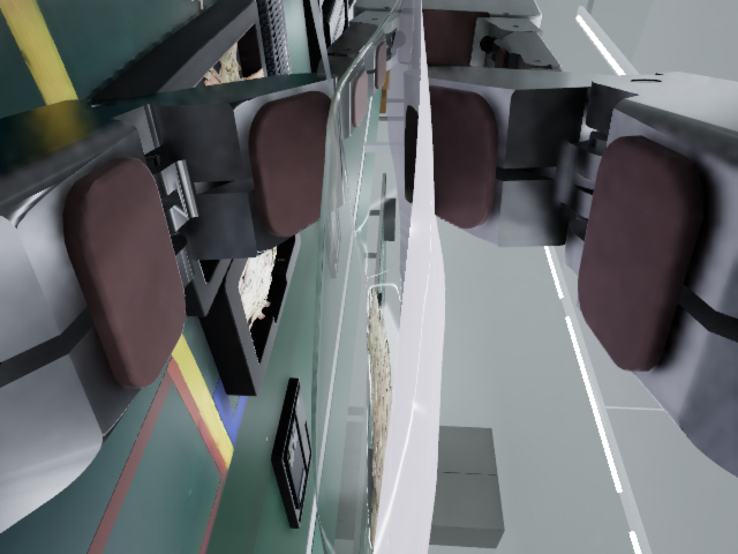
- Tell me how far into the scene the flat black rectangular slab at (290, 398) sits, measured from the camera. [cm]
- about 63.2 cm
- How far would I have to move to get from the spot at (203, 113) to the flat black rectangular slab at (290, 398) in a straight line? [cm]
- about 57.4 cm
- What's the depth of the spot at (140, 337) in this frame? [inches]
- about 2.6 in
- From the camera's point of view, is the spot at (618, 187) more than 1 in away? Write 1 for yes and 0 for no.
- 1
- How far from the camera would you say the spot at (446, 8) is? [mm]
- about 401 mm
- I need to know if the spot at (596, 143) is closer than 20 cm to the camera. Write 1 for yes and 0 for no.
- 1
